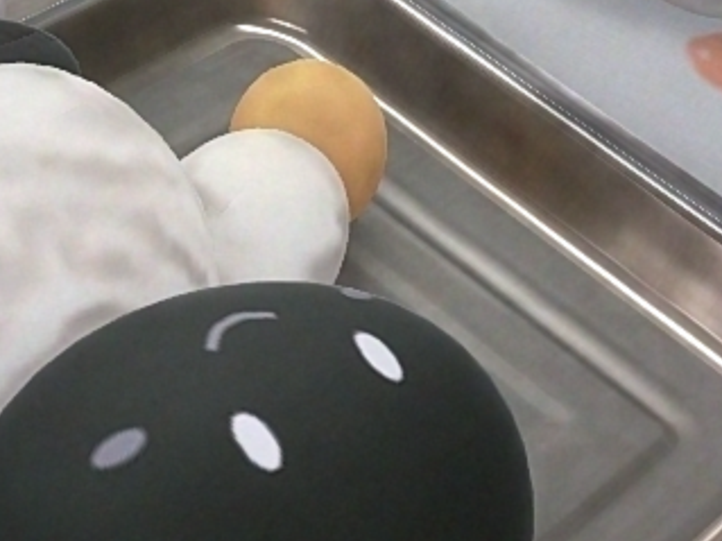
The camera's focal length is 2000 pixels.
- the spot at [356, 410] distance from lens: 25cm
- depth gap the spot at [589, 150] vs the spot at [105, 222]: 10cm
- sensor-to-spot at [361, 112] distance: 34cm
